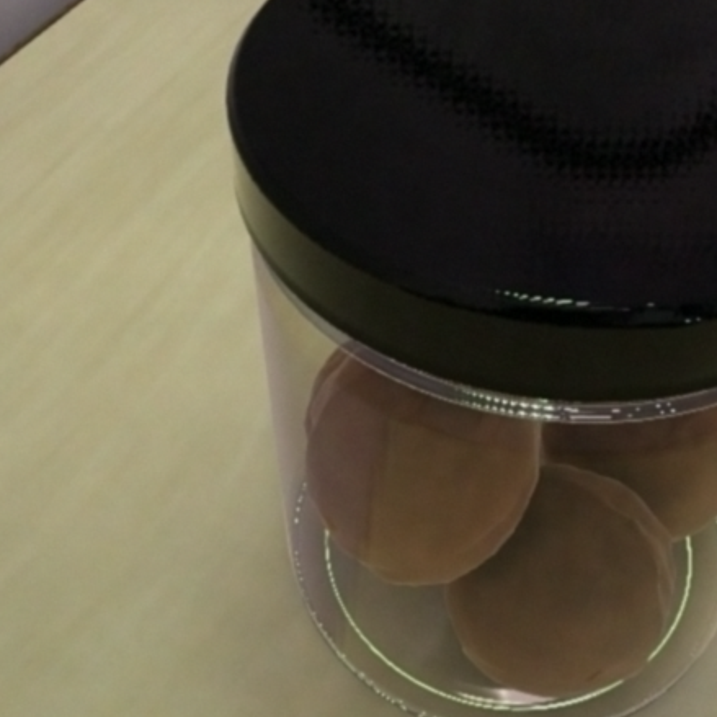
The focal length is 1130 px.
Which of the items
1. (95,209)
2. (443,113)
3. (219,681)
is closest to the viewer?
(443,113)

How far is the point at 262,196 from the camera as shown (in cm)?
12.2

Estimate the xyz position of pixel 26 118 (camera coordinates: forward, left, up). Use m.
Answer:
(0.298, 0.087, 0.063)

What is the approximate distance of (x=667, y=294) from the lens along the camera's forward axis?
10.7 centimetres

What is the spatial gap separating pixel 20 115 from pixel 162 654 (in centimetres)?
16.3

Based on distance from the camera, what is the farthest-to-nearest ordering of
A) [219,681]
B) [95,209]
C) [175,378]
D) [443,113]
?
[95,209] > [175,378] > [219,681] > [443,113]

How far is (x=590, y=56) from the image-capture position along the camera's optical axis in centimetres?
13.4

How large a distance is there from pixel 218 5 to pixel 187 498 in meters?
0.175

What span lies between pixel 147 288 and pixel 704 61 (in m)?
0.153

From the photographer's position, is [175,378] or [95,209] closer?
[175,378]

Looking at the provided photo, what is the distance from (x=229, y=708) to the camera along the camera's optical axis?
0.191 metres

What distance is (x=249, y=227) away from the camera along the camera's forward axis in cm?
13.2

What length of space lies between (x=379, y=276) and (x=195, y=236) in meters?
0.161

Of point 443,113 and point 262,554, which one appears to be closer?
point 443,113

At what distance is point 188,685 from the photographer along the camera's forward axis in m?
0.193

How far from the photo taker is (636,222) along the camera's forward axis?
0.375 ft

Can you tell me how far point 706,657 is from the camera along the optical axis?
19.4 cm

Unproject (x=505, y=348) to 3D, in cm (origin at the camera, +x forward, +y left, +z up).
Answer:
(11.1, -1.5, 0.1)

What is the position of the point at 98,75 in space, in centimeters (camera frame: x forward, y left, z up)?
(31.0, 7.1, 7.8)

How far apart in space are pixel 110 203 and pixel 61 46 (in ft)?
0.236

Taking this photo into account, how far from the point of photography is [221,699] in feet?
0.629

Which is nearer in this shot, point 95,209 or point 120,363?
point 120,363

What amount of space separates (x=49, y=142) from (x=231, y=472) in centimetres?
11.7
